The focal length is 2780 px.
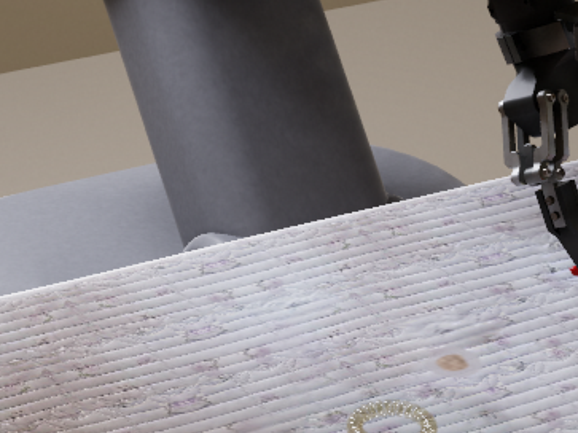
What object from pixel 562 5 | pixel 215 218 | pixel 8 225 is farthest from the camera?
pixel 8 225

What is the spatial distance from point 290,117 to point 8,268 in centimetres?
28.6

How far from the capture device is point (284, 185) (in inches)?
90.09

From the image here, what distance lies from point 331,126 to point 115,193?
11.18 inches

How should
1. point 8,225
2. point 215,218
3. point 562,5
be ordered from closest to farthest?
point 562,5, point 215,218, point 8,225

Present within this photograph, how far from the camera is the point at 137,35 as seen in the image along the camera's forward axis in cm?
233.0

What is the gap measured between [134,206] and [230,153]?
0.789 feet

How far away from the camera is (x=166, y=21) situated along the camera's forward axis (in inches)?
90.77

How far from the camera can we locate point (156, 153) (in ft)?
7.69

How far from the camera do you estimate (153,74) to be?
2.32 metres

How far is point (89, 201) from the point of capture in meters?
2.51

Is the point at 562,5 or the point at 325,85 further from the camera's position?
the point at 325,85

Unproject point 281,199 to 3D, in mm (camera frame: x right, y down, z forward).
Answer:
(-7, -14, 2283)

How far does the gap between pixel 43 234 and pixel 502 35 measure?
2.724ft

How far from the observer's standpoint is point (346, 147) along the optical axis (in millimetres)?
2323

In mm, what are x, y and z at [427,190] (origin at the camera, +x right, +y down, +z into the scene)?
(127, -24, 2561)

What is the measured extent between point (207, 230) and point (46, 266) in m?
0.18

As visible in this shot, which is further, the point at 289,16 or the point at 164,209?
the point at 164,209

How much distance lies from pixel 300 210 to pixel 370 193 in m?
0.07

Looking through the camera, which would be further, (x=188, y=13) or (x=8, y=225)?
(x=8, y=225)

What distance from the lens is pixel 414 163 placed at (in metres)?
2.62

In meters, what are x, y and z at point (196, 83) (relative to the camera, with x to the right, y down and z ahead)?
(-0.076, -0.110, 2.294)

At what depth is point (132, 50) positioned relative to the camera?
234.3 centimetres
